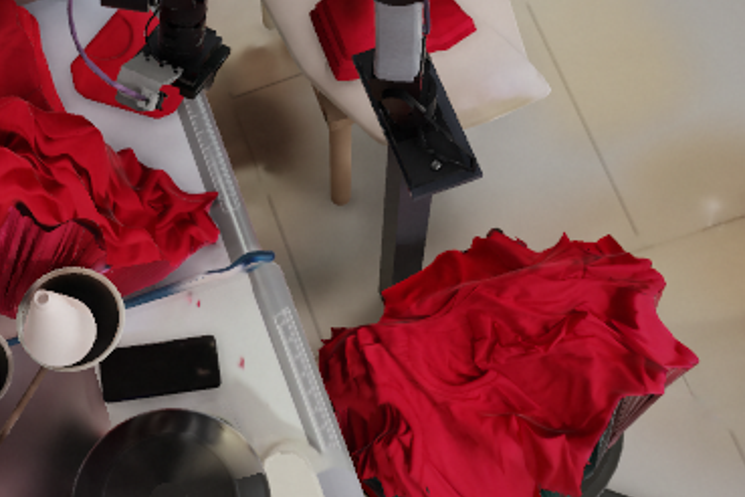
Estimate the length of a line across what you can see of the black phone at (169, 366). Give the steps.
Real span ≈ 15.0 cm
Endpoints: (101, 377), (217, 360)
Apparent span = √((217 − 101)² + (377 − 360)²) = 117 px
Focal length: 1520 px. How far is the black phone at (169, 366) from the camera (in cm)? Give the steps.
Distance from the camera = focal length × real span ÷ apparent span = 1520 × 15.0 ÷ 117 = 194.9 cm
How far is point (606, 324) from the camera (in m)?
2.099
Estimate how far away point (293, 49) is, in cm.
242.7
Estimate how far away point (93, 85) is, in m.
2.101
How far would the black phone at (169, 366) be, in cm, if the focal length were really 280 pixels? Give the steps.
Distance from the camera = focal length × real span ÷ apparent span = 280 × 15.0 ÷ 117 = 35.9 cm
